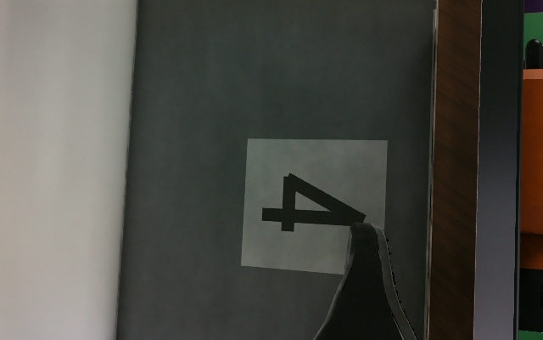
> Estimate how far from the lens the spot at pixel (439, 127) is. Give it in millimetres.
124 mm or so.
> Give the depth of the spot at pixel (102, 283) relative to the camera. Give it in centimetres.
I'd say 18.2 cm.
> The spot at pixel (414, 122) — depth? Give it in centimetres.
Roughly 16.4 cm from the viewpoint.
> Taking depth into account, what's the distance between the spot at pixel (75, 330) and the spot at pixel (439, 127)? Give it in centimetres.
approx 13.0 cm
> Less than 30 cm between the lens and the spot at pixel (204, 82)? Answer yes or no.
yes
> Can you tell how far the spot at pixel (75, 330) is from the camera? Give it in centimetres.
It's about 16.9 cm away.
